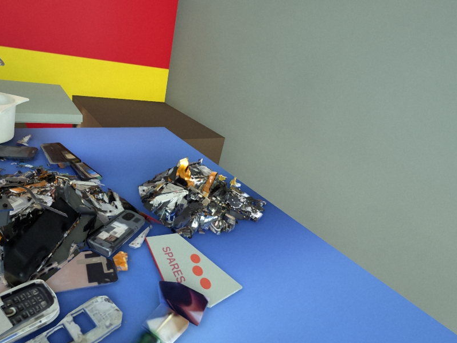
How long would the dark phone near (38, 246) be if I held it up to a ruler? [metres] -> 0.139 meters.
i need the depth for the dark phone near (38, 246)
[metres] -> 0.408 meters.
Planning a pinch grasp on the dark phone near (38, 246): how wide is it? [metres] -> 0.052 meters.
